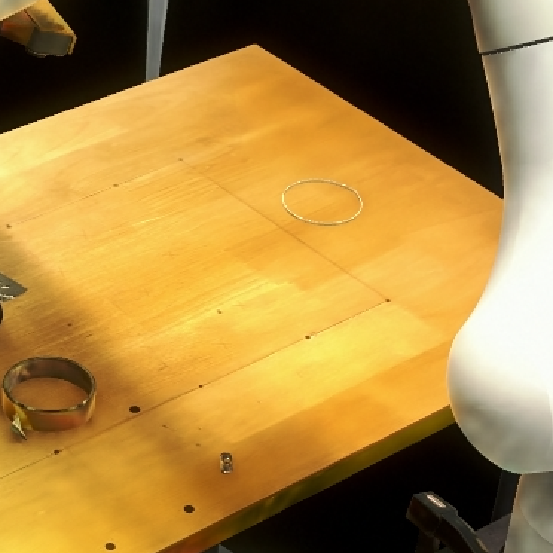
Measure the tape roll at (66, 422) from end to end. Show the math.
True size ~ 8.4 cm
Edge pixels: (2, 404), (96, 383)
Size in the image = sqrt((96 - 2)**2 + (404 - 383)**2) = 96 px
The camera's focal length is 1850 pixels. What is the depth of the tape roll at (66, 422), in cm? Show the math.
Depth = focal length * true size / size in the image = 1850 * 8.4 / 96 = 161.9 cm
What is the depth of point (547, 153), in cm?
105.9
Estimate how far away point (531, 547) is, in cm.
117.3
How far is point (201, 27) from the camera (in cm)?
223.3
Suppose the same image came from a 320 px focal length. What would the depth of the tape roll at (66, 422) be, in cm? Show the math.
Depth = focal length * true size / size in the image = 320 * 8.4 / 96 = 28.0 cm
